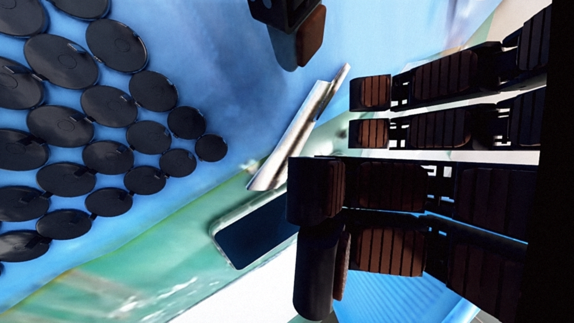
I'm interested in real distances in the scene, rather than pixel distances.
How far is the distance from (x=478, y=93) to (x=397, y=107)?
34mm

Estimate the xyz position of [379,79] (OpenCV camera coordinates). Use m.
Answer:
(0.056, -0.050, 0.102)

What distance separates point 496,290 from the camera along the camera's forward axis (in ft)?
0.156

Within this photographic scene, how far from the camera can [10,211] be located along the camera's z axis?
0.089 m

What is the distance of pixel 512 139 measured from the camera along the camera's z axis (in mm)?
60

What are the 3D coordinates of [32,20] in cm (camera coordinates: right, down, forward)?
(-10.5, -5.8, 6.9)

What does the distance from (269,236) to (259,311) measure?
17.5 cm

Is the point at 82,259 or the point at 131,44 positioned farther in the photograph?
the point at 82,259

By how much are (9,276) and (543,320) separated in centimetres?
22.7

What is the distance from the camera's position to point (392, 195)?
0.063m

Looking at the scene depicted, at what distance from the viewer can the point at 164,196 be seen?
0.126 metres

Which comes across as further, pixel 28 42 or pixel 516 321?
pixel 28 42

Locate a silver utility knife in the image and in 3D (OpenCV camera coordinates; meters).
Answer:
(300, 133), at (0.012, -0.025, 0.149)

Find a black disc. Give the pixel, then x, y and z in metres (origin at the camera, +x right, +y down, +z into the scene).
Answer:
(106,99), at (-0.095, -0.033, 0.089)

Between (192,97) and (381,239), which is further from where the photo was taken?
(192,97)

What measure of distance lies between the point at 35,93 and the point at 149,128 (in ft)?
0.138

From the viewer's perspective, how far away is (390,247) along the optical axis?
0.062 metres

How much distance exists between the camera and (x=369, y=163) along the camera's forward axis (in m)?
0.063

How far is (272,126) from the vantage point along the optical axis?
14.3cm
